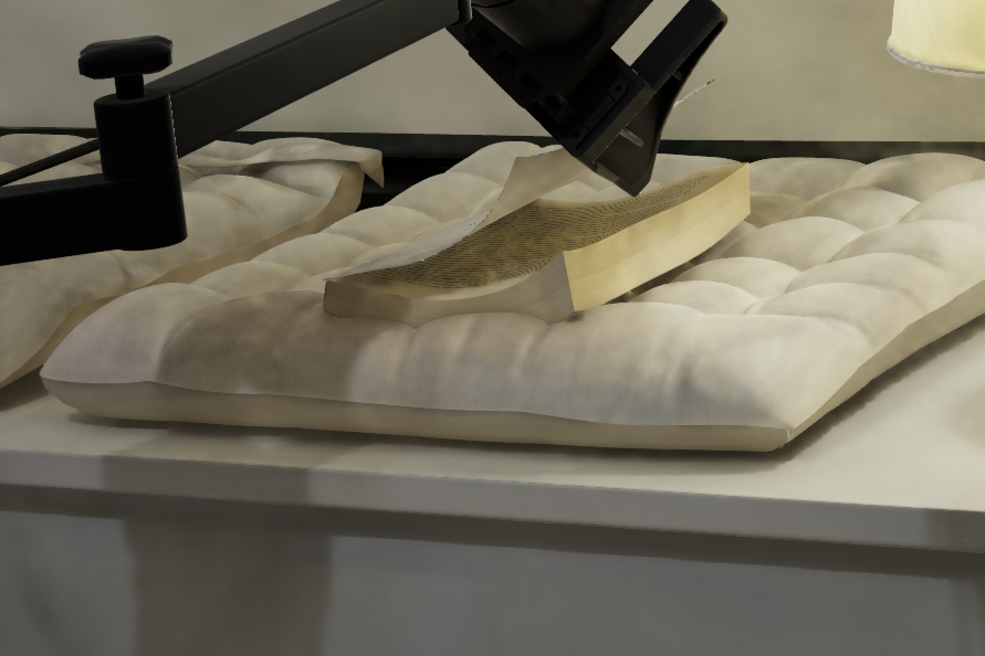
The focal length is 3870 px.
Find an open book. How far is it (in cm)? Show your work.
Location: (541, 237)
Opposite edges: (507, 180), (575, 315)
Size in pixels = √((575 - 507)² + (315 - 180)²) = 151 px
Actual size ≈ 7.4 cm
Distance = focal length · actual size / size in pixels = 3870 · 7.4 / 151 = 189.7 cm
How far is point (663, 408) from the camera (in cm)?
181.9
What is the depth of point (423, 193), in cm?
221.1
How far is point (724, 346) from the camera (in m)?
1.821
